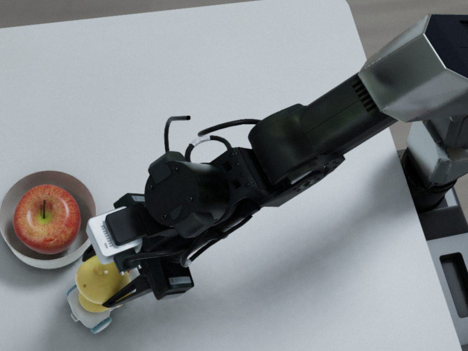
[request] Need depth of the red apple from the camera. Report lengths in mm.
[reply] 912 mm
[request] For a two-finger grasp, how wide is the red apple? Report lengths in mm.
[reply] 75 mm
